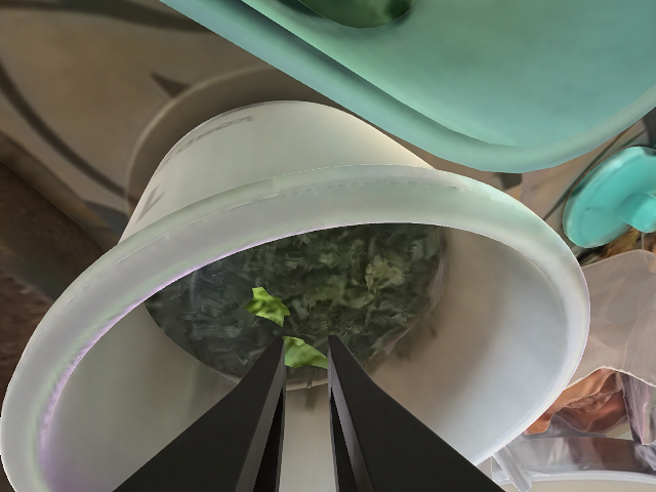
**Question:** Which is closer to where the photo was taken from, point (403, 195) or the green leaf at (297, 345)?
**Answer:** Point (403, 195), it seems.

**Question:** So how far away from us is point (24, 452) in this picture?
**Answer:** Its depth is about 2.9 inches.

**Question:** Is the teal lid at (599, 215) nearer to the point the photo was taken from than point (504, 205)? Yes or no?
**Answer:** No.

**Question:** For point (645, 157) and point (115, 460), how much farther from the camera is the first?
**Answer:** 3.6 inches more distance.

